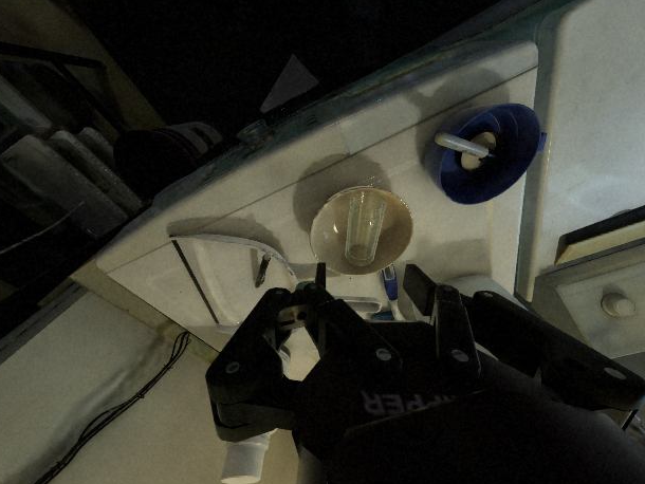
the clear container located at (361, 238) to the surface at (288, 351) straight line (m):
0.380
the surface at (288, 351) distance from lens (m):
0.505
the surface at (325, 212) to the blue bowl located at (519, 145) straight line (m):
0.246
the surface at (325, 212)-to-surface at (477, 230) depth gap (m):
0.046
range delta the surface at (19, 440) minus the blue bowl located at (519, 145) (m):
0.056
measured depth of the clear container located at (361, 238) (m):
0.273
the surface at (42, 187) observed depth (m):
0.733
